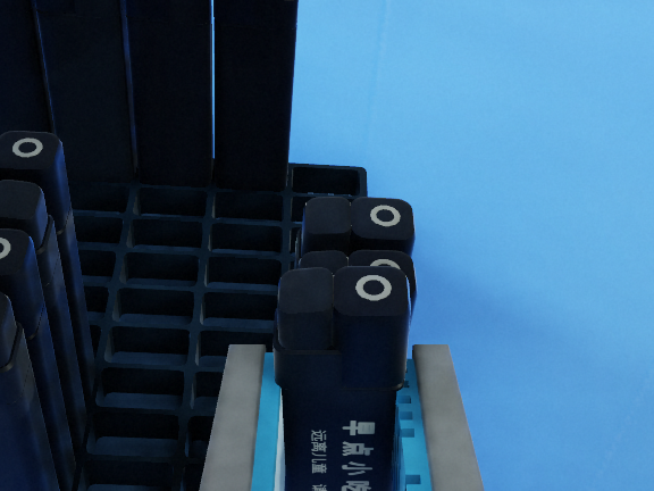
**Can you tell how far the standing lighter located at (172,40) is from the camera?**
0.239 m.

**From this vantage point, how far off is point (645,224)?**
0.295 m.

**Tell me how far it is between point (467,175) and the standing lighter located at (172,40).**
0.108 m.

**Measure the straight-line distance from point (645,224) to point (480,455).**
0.102 m.

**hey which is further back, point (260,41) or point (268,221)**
Point (268,221).

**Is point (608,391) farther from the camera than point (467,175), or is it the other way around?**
Point (467,175).

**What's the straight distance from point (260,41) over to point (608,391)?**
0.123 m.

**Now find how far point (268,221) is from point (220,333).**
0.051 m.

